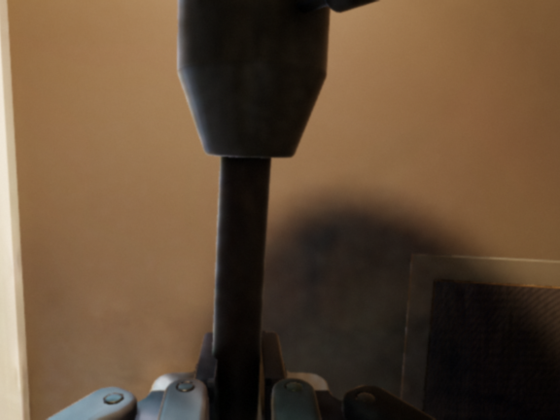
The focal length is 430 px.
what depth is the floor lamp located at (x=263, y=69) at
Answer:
0.113 m
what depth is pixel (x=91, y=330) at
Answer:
0.453 m
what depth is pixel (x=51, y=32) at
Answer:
0.413 m
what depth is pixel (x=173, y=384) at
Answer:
0.118 m
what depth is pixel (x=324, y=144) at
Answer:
0.404 m
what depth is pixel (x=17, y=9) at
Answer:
0.412 m
